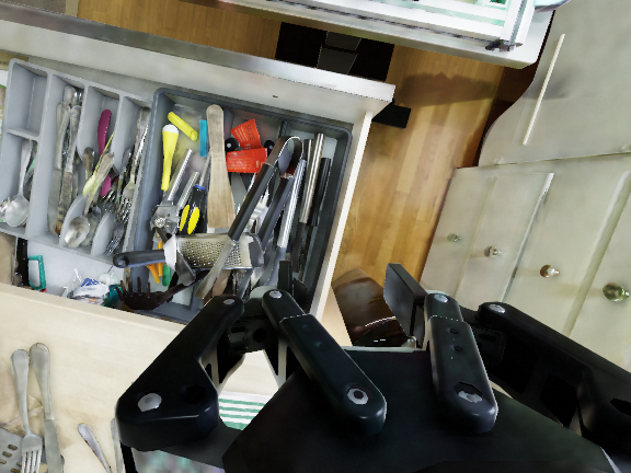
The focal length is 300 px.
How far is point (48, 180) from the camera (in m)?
0.560
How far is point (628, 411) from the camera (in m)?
0.072
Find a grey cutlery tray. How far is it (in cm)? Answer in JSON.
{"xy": [32, 99], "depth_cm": 55.0}
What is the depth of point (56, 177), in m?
0.559
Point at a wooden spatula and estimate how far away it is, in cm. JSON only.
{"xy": [225, 216], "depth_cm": 53.2}
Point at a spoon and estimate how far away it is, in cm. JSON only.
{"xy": [13, 214], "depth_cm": 54.8}
